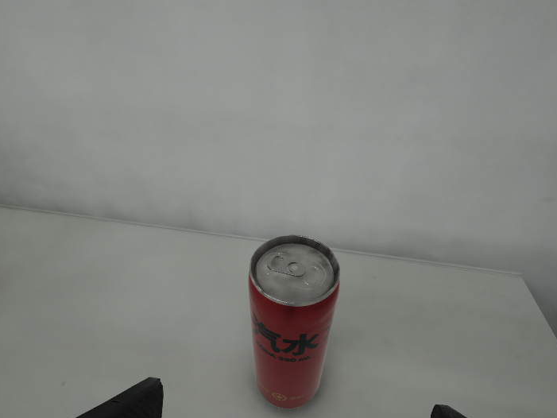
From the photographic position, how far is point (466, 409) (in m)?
0.259

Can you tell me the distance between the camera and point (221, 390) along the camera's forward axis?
0.268 metres

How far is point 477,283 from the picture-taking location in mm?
365

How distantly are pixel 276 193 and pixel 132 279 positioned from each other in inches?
7.79

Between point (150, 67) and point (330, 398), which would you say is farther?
point (150, 67)

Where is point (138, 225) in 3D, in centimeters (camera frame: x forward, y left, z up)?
(43.9, 20.0, -2.3)

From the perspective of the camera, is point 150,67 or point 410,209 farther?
point 410,209

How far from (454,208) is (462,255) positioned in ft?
0.243

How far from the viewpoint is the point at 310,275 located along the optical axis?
0.607ft

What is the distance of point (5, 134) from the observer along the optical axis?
0.384 m

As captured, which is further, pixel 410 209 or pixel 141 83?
pixel 410 209

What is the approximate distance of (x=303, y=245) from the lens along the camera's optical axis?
8.10 inches

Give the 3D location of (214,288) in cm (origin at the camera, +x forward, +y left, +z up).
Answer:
(35.4, 7.4, -9.1)

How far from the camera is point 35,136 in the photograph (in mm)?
377

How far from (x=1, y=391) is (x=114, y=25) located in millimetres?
339

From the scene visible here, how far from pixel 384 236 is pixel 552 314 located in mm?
254

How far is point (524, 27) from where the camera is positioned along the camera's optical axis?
234mm

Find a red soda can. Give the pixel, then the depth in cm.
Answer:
[307, 288], 17.7 cm
